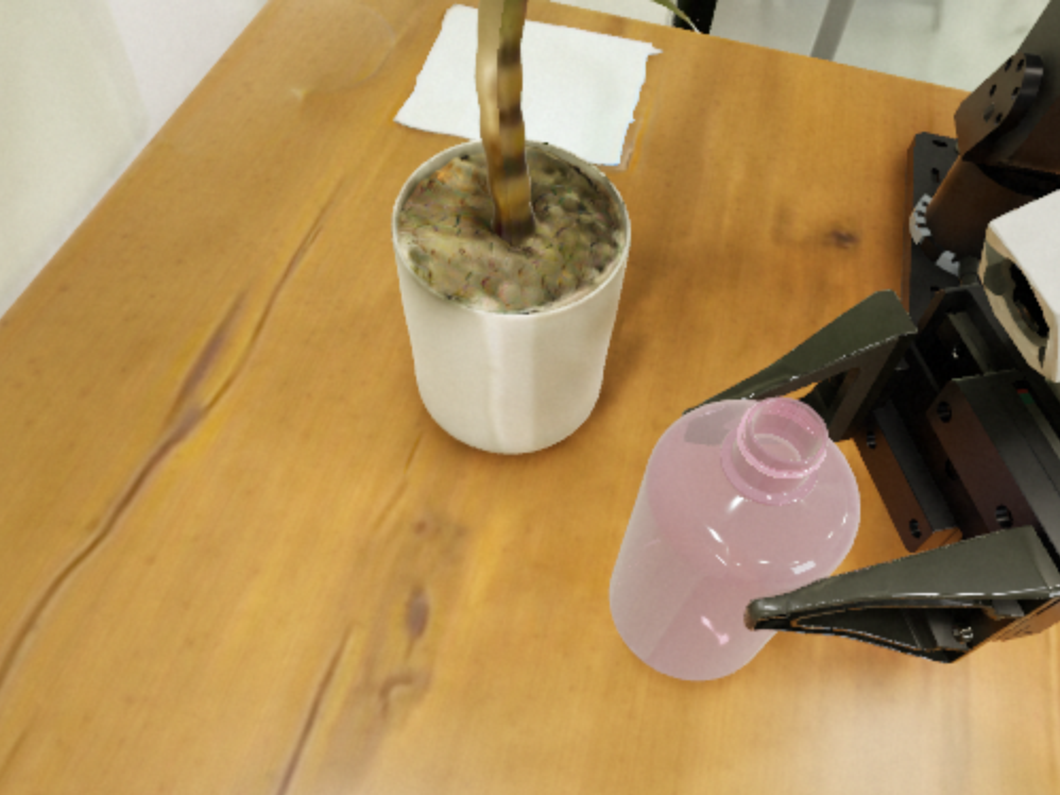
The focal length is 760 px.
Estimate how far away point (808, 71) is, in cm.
57.8
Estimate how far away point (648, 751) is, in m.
0.317
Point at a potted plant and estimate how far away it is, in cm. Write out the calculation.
Pixel: (491, 309)
Endpoints: (395, 203), (628, 250)
Span in pixels = √((628 − 395)² + (250 − 203)²) = 238 px
Physical span ≈ 10.2 cm
Depth = focal length × physical span ÷ span in pixels = 760 × 10.2 ÷ 238 = 32.6 cm
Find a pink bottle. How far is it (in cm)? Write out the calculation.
Pixel: (680, 555)
Endpoints: (648, 460), (789, 592)
Span in pixels = √((789 − 648)² + (592 − 460)²) = 193 px
Physical span ≈ 5.5 cm
Depth = focal length × physical span ÷ span in pixels = 760 × 5.5 ÷ 193 = 21.7 cm
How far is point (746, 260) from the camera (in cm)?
46.9
